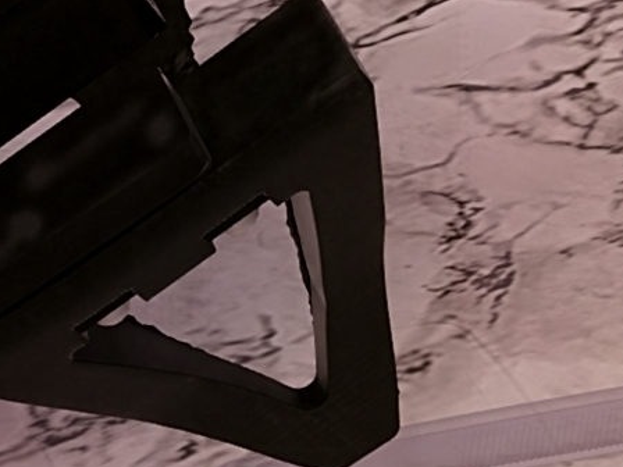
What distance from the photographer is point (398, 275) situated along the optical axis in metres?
0.661

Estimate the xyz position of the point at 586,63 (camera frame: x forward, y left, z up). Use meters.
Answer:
(0.726, -0.054, 0.034)

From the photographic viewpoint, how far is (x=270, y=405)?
1.664ft

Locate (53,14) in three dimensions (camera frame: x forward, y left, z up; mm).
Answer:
(462, 32, 27)

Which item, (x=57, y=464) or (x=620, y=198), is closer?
(x=57, y=464)

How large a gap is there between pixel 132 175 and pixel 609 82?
273 mm

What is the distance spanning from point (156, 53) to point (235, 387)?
4.03 inches

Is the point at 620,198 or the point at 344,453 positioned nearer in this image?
the point at 344,453

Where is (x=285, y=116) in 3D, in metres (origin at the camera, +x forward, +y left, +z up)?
(0.460, 0.003, 0.015)

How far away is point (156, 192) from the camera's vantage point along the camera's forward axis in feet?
1.506

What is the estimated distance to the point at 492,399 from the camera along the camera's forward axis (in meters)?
0.624

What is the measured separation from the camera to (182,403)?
1.635 feet

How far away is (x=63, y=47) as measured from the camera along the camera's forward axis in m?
0.466

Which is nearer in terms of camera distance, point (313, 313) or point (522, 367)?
point (313, 313)

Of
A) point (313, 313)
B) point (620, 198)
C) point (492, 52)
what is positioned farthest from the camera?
point (492, 52)

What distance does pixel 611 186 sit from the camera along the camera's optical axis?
2.243ft

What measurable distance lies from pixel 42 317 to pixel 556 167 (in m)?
0.242

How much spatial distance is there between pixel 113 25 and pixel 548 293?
0.661ft

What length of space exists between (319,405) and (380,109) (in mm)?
208

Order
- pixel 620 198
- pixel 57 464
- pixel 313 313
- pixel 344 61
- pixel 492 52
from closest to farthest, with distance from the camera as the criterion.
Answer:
1. pixel 344 61
2. pixel 313 313
3. pixel 57 464
4. pixel 620 198
5. pixel 492 52

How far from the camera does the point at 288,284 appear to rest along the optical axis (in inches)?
26.00

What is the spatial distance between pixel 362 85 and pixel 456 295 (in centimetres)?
19.6

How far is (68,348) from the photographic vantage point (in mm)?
472
